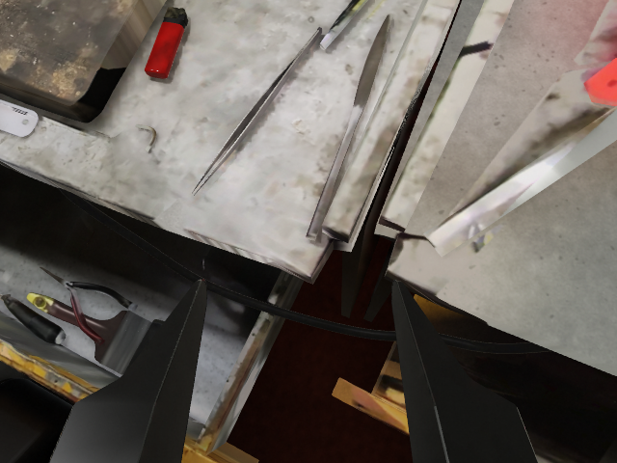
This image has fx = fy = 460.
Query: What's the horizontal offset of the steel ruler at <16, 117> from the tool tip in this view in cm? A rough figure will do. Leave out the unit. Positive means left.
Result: 25
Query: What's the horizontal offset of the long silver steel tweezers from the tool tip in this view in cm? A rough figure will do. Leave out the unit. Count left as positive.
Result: 4
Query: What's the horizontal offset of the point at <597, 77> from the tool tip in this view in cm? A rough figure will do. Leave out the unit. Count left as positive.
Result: -23
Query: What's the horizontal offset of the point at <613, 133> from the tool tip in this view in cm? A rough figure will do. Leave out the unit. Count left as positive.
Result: -24
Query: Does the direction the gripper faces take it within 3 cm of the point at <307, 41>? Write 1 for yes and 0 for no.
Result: 0
